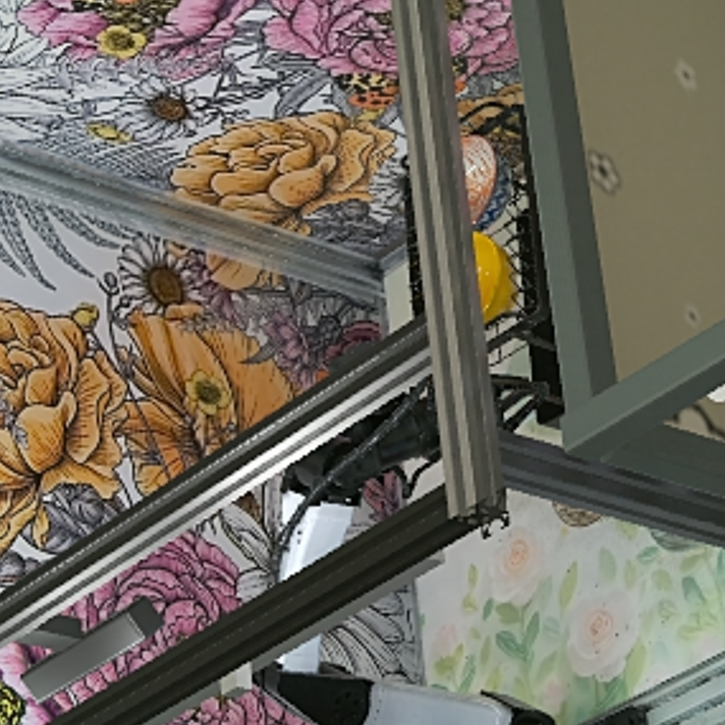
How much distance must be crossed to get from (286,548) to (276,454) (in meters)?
0.828

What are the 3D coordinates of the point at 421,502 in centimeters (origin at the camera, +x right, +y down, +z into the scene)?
(4.2, 10.1, 240.2)

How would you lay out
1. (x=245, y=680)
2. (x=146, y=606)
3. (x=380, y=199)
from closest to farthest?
(x=245, y=680) → (x=146, y=606) → (x=380, y=199)

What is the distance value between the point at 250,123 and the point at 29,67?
29.2 cm

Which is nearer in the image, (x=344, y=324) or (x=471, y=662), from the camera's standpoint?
(x=471, y=662)

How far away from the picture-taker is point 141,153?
3.981 meters

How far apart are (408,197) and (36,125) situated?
0.457 metres

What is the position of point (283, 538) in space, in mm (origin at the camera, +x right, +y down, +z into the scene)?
(-80, 178, 3389)

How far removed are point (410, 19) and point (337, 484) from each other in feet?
3.021

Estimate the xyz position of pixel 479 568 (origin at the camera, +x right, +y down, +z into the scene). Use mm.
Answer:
(137, 242, 3921)

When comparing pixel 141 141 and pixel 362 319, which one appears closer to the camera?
pixel 141 141

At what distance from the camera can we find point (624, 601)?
3710 millimetres

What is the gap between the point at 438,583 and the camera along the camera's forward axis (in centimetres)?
397.3

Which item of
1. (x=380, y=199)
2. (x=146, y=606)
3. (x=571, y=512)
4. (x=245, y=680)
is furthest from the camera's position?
(x=380, y=199)

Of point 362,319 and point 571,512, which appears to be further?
point 362,319

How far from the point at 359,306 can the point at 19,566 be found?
72.9cm

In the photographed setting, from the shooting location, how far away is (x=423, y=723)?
3.521m

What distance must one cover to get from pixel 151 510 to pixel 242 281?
1464mm

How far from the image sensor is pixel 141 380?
3.949 m

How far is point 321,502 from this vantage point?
3.379 metres

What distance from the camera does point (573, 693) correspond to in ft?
12.270

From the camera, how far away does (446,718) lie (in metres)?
3.536

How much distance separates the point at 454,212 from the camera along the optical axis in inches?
97.84
